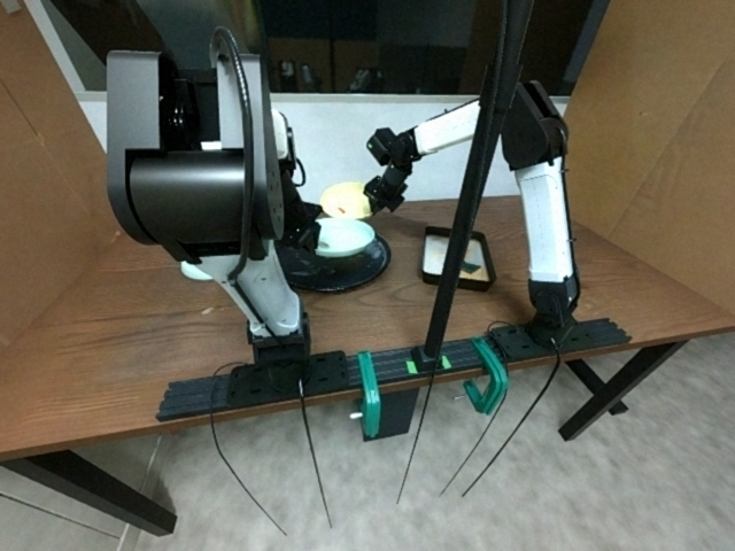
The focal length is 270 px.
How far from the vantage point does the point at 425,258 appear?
0.790m

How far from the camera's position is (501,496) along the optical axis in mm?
967

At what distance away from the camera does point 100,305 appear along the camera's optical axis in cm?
63.4

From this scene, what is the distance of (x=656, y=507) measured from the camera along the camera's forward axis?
3.122 feet

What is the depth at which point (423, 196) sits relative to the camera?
1.168 m

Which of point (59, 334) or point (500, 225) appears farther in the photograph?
point (500, 225)

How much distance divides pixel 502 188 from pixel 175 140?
129.9 cm

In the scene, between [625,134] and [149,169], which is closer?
[149,169]

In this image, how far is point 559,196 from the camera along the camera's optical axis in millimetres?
431

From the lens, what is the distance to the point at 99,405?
17.85 inches

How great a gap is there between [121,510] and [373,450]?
0.757 metres

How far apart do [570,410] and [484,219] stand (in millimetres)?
951

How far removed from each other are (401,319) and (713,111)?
3.028 feet

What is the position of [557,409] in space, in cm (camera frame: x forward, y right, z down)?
(122.0, 84.9, 59.8)

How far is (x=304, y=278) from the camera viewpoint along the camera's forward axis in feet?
2.384

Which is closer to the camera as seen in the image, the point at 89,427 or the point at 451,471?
the point at 89,427

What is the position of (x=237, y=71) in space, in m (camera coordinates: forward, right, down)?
(0.134, -0.064, -0.100)
